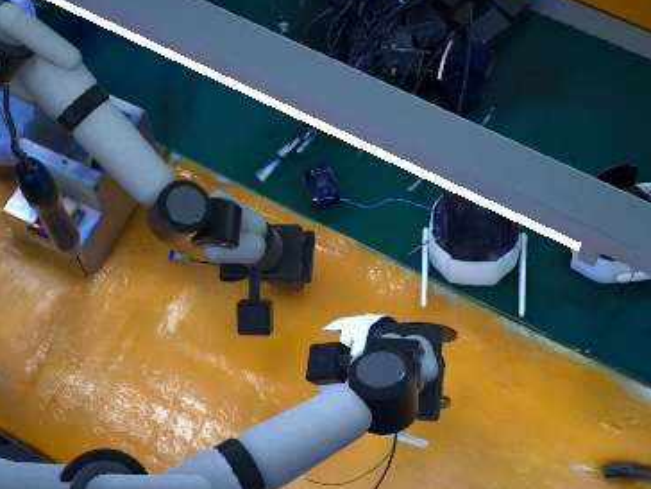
If you stretched a string from pixel [417, 350] straight to pixel [519, 305], how long would it be?
[A] 0.48 m
[B] 0.74 m
[C] 1.13 m
[D] 1.72 m
=> A
So how far away from us is pixel [417, 350] in this picture?
[A] 2.05 m
[B] 0.60 m
[C] 1.36 m
[D] 0.90 m
=> C
How far is pixel [560, 17] from pixel [306, 60]?
[A] 1.07 m
[B] 1.58 m
[C] 0.49 m
[D] 0.72 m
=> A
